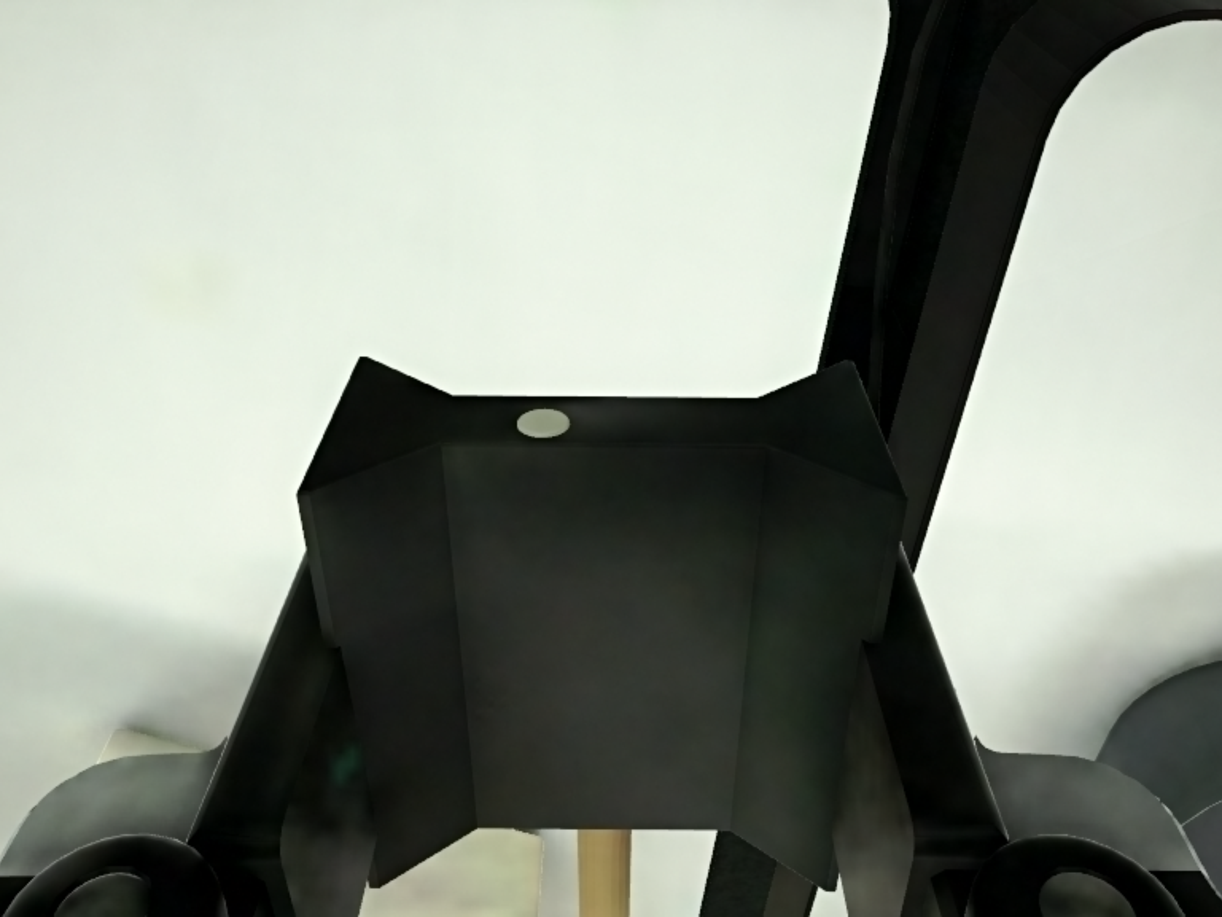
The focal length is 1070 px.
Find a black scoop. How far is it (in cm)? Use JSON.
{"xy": [451, 558], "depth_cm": 8.4}
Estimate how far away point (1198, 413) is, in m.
0.166
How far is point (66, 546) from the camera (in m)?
0.193
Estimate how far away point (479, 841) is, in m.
0.231
